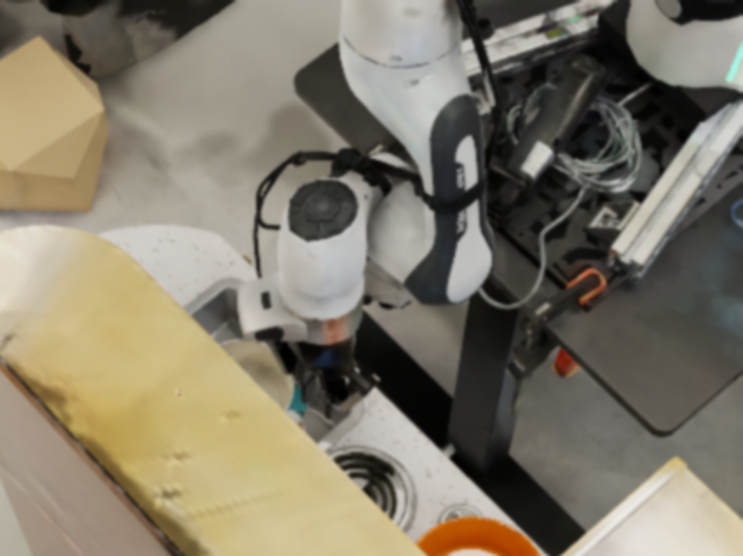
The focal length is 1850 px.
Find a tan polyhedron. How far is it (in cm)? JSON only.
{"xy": [35, 114], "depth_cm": 283.6}
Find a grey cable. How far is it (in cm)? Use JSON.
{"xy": [620, 119], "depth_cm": 203.4}
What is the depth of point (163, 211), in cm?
295.7
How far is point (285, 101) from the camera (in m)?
3.026
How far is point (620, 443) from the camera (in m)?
2.745
